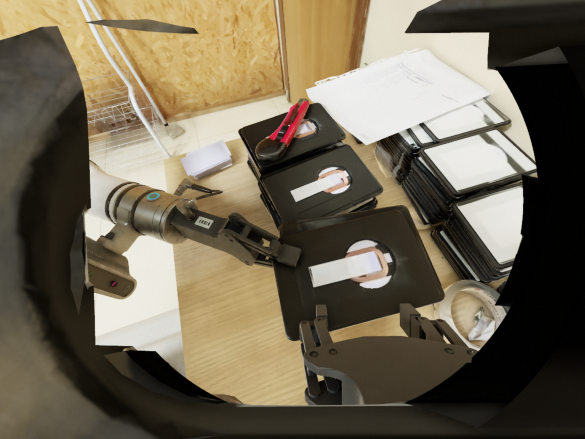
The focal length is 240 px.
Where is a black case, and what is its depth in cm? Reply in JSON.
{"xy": [401, 281], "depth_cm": 23.3}
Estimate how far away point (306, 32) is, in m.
1.150
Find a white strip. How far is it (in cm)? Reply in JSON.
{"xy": [355, 265], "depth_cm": 24.2}
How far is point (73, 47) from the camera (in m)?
1.277
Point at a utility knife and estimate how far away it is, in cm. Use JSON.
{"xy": [270, 148], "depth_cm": 37.0}
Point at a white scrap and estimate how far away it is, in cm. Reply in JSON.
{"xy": [485, 326], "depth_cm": 35.4}
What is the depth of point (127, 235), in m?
0.277
